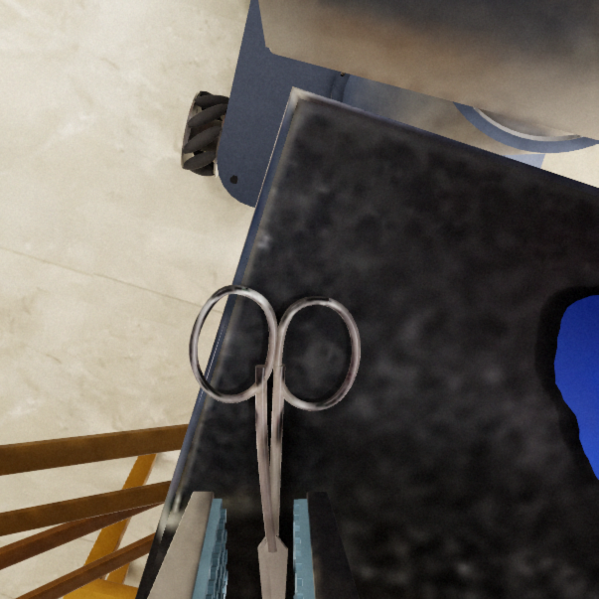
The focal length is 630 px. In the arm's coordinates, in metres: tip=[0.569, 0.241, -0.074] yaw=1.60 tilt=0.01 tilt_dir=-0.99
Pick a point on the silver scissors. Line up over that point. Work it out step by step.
Silver scissors: at (275, 588)
Going straight down, the gripper lands at: (263, 498)
Offset right in the image ~ 0.003 m
Offset up in the image ~ -0.027 m
Image right, in the arm's axes = (cos(yaw), sin(yaw)) = (cos(1.60), sin(1.60)) = (-0.029, 1.000)
Image up, in the arm's axes = (-sin(yaw), cos(yaw)) = (-1.000, -0.029)
Move = offset right * image right + offset up * image up = 0.003 * (-0.029, 1.000) + (-0.027) * (-1.000, -0.029) = (0.027, 0.004) m
Target = tip + move = (0.569, 0.241) + (0.027, 0.004) = (0.596, 0.245) m
Distance to move = sqrt(0.027**2 + 0.004**2) = 0.027 m
Lined up before the move (within 0.02 m)? 0.027 >= 0.02, so no
